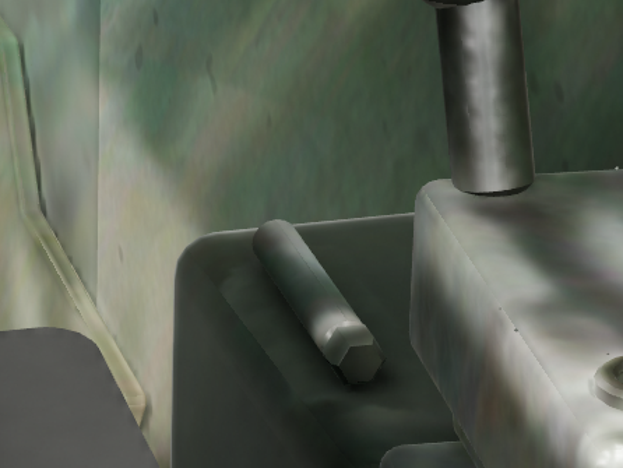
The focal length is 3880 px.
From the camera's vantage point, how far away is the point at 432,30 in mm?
994

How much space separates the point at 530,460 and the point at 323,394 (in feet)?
0.699

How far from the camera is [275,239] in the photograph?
0.669 m

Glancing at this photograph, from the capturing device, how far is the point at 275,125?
1130 mm

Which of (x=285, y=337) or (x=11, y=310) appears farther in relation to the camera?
(x=11, y=310)

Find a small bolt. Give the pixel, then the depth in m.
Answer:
(356, 366), 0.632 m

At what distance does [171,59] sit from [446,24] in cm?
77.7

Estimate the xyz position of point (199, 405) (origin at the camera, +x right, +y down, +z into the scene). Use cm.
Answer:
(-2.0, 3.0, 68.5)

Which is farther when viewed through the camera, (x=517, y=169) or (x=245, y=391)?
(x=245, y=391)

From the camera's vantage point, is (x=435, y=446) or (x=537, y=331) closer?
(x=537, y=331)

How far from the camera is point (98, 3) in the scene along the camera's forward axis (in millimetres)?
1310

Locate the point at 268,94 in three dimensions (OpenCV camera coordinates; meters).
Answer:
(-0.012, -0.041, 1.134)

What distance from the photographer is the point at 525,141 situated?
1.508 ft

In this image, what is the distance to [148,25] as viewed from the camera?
125.2cm

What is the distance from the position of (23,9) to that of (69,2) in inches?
2.70

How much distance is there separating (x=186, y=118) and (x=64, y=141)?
0.159 meters

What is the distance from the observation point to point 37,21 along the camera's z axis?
1.394 m

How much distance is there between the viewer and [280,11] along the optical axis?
3.662ft
